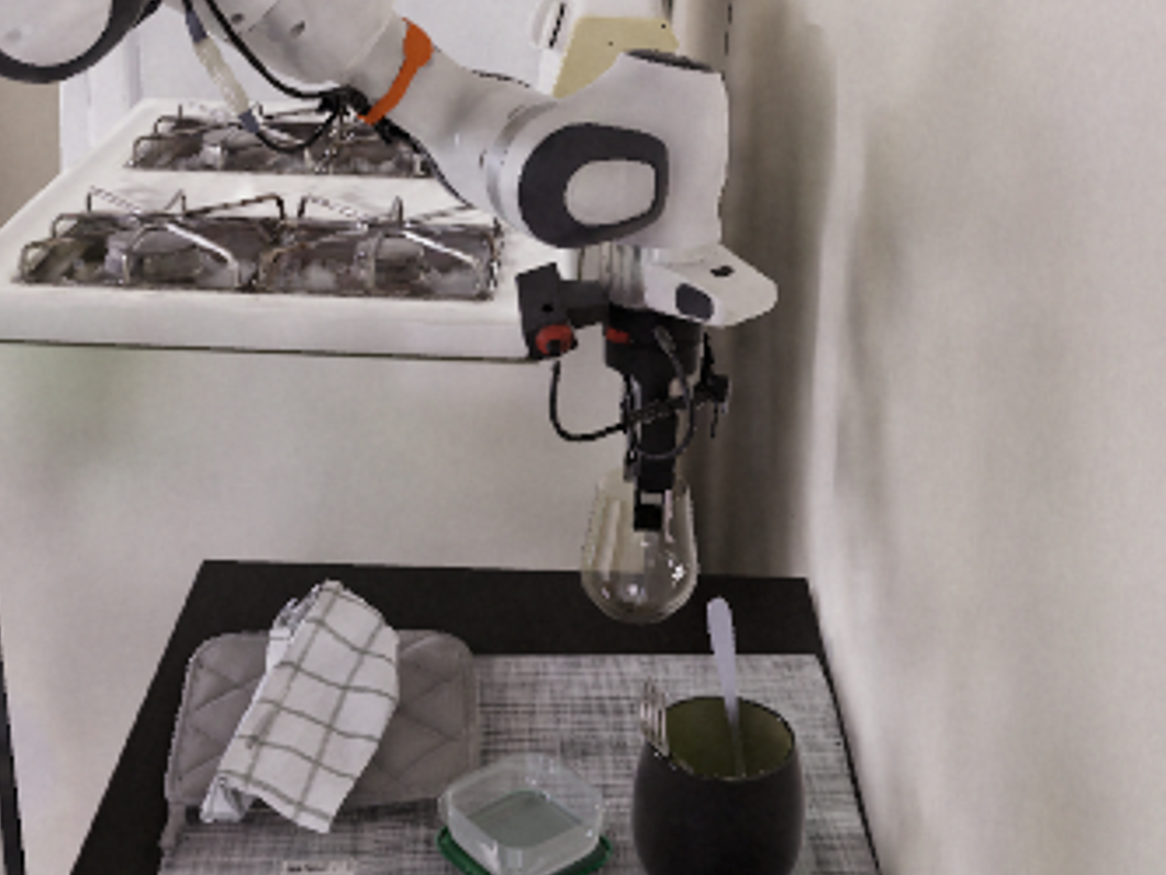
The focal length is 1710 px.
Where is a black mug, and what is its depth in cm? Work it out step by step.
Position in the image: (723, 859)
Edge pixels: (631, 810), (805, 810)
Apparent size = 805 - 631 = 174 px
Real size ~ 10.1 cm
Distance = focal length * real size / apparent size = 1710 * 10.1 / 174 = 99.3 cm
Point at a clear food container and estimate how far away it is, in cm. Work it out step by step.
Position in the image: (519, 838)
Edge pixels: (462, 847), (589, 784)
Apparent size = sqrt((589 - 462)**2 + (847 - 784)**2) = 142 px
Real size ~ 9.0 cm
Distance = focal length * real size / apparent size = 1710 * 9.0 / 142 = 108.4 cm
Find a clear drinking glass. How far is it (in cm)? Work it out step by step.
Position in the image: (625, 554)
Edge pixels: (584, 544), (693, 544)
Apparent size = 693 - 584 = 109 px
Real size ~ 8.2 cm
Distance = focal length * real size / apparent size = 1710 * 8.2 / 109 = 128.6 cm
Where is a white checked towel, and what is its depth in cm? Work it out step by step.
Position in the image: (292, 761)
Edge pixels: (256, 696), (378, 742)
Apparent size = sqrt((378 - 256)**2 + (742 - 696)**2) = 130 px
Real size ~ 8.7 cm
Distance = focal length * real size / apparent size = 1710 * 8.7 / 130 = 114.4 cm
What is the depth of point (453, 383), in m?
1.50
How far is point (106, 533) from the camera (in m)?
1.56
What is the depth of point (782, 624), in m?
1.34
